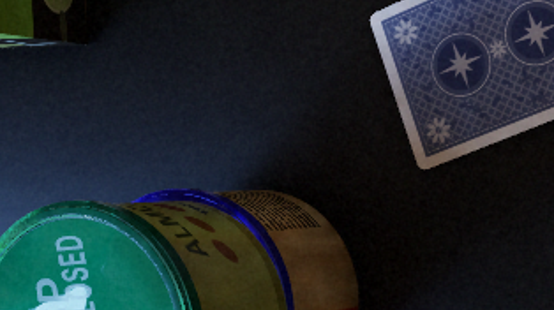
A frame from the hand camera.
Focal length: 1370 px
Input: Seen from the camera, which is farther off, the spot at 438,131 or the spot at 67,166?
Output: the spot at 67,166
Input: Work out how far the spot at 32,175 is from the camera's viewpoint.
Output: 0.602 metres
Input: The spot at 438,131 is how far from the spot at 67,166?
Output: 0.172 metres
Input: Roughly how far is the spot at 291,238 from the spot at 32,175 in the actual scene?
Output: 0.156 metres
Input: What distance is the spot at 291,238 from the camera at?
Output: 0.494 metres
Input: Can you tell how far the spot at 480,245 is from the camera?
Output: 0.500 metres
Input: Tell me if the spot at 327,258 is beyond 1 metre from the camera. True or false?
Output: false
